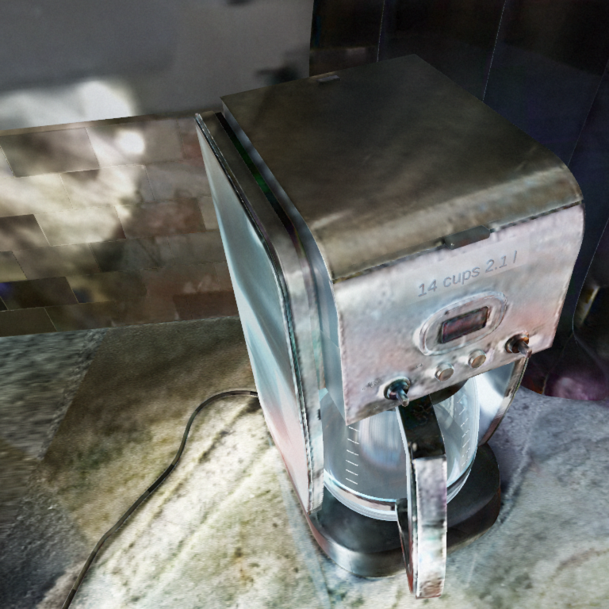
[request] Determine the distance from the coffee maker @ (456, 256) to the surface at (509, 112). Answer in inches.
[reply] 12.4 inches
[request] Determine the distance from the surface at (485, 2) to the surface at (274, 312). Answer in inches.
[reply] 12.7 inches
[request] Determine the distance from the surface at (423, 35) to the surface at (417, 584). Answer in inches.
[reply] 17.8 inches
